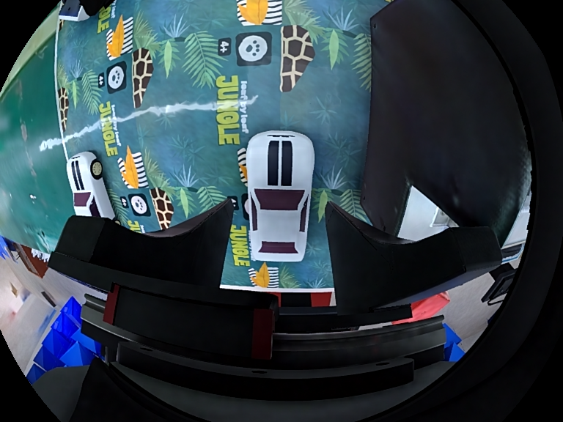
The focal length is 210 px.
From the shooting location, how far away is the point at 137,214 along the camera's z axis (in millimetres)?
213

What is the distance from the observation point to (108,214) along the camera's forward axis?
196 mm

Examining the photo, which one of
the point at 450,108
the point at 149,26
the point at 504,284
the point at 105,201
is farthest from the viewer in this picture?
the point at 504,284

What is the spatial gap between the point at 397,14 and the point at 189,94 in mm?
169

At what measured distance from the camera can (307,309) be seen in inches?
11.58

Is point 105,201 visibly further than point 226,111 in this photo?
Yes

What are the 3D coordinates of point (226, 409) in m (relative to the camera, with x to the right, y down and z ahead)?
(-0.006, 0.022, 0.015)

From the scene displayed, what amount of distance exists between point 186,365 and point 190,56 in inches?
7.79

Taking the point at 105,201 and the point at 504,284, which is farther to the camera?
the point at 504,284

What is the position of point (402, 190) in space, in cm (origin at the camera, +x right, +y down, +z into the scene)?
(7.4, -1.3, 11.3)

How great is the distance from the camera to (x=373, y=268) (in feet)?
0.237

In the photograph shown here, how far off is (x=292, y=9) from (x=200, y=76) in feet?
0.311

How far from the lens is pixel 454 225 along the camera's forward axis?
0.109m

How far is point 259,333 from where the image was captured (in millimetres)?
26

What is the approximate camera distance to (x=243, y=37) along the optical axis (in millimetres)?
126

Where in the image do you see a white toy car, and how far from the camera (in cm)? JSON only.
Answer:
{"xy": [86, 175], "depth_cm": 15.9}

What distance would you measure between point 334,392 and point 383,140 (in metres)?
0.152

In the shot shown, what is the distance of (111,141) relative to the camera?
0.545 feet
